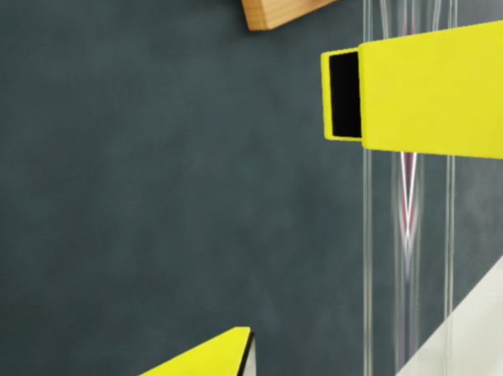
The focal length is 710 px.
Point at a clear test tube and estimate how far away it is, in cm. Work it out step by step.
Position in the image: (418, 295)
Endpoints: (363, 317), (452, 317)
Apparent size = 452 - 363 = 89 px
Actual size ≈ 1.8 cm
Depth = focal length × actual size / apparent size = 710 × 1.8 / 89 = 14.4 cm
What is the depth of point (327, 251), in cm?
44.7
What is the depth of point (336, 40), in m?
0.438
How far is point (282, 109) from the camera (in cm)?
40.3
